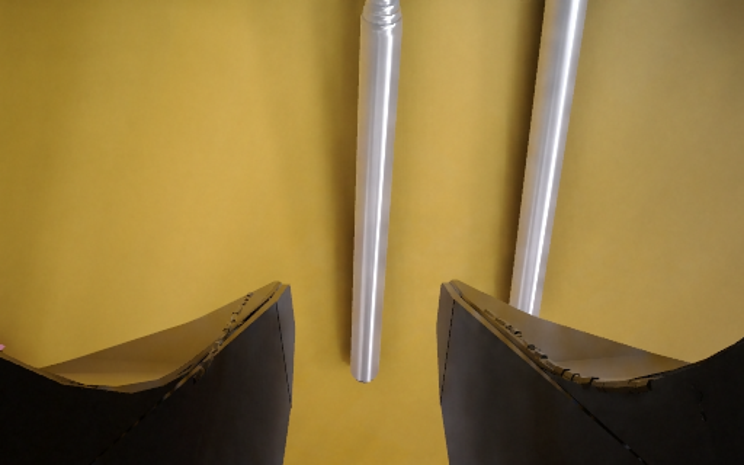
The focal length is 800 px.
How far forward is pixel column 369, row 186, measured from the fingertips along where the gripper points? Around 7.2 cm to go.
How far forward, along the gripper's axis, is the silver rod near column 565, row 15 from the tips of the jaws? 7.9 cm.
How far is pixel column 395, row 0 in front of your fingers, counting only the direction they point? Something like 7.5 cm.
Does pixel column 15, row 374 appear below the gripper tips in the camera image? Yes.
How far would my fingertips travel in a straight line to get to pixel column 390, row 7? Pixel column 390, row 7 is 7.4 cm away.
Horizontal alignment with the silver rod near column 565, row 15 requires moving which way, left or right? Right, no doubt.
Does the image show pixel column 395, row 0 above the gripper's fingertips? Yes.
